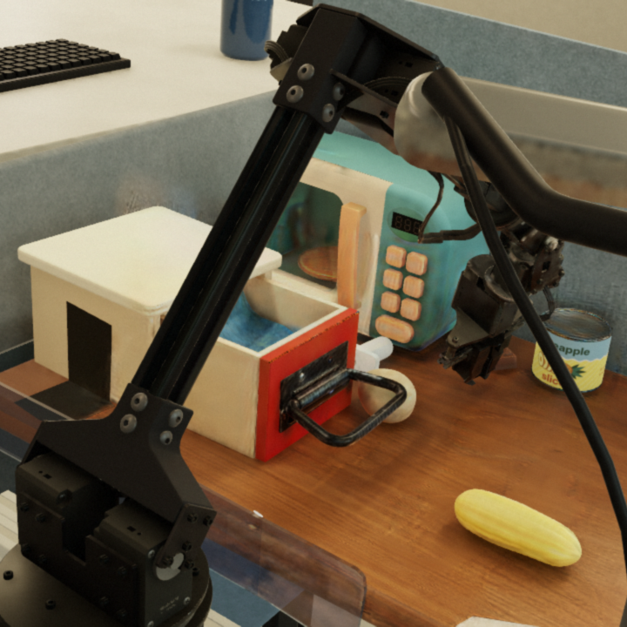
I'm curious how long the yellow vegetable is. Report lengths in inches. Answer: 3.6
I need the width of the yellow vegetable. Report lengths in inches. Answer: 1.2
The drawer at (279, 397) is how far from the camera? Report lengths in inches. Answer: 29.4
